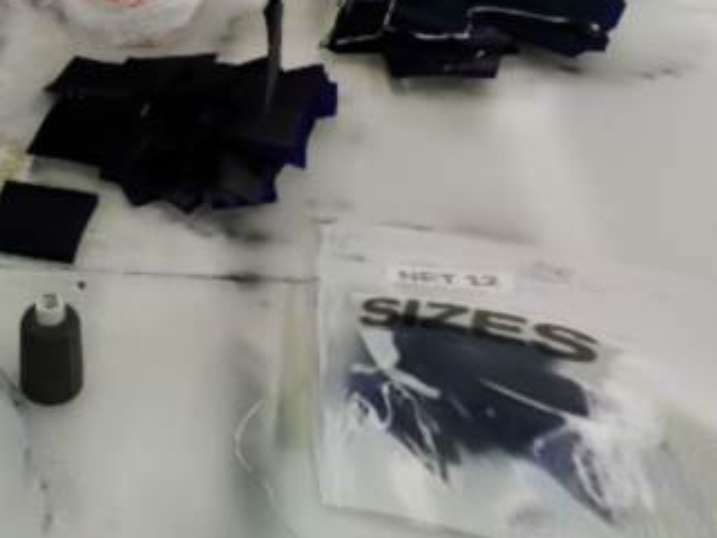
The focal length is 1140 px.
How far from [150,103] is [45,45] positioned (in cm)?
20.3

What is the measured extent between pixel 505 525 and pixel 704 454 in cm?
21.3

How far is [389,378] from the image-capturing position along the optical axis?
112.0 cm

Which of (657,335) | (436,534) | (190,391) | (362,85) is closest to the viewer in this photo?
(436,534)

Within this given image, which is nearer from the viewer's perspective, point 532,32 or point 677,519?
point 677,519

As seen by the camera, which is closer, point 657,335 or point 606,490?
point 606,490

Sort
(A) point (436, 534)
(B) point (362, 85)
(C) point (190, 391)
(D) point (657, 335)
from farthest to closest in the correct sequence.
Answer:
1. (B) point (362, 85)
2. (D) point (657, 335)
3. (C) point (190, 391)
4. (A) point (436, 534)

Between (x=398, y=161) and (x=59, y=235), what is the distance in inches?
17.46

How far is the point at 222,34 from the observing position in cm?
161.5

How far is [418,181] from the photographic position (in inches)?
55.93

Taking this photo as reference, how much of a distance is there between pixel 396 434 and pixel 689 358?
0.359m

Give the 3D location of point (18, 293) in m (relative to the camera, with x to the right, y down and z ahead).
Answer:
(-0.357, 0.027, 1.177)

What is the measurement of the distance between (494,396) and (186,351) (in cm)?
30.6

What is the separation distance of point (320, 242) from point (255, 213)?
8.7cm

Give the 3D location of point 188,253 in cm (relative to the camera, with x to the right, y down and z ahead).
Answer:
(-18.9, -1.7, 126.3)

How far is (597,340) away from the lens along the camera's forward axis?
122.4 centimetres

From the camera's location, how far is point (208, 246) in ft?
4.186

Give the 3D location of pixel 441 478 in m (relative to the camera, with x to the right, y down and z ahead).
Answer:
(0.072, 0.188, 1.055)

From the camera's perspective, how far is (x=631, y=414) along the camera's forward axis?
1134mm

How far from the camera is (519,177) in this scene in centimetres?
145.6

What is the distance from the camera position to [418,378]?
1.121 m

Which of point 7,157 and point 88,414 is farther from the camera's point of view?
point 7,157

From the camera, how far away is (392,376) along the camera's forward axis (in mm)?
1122
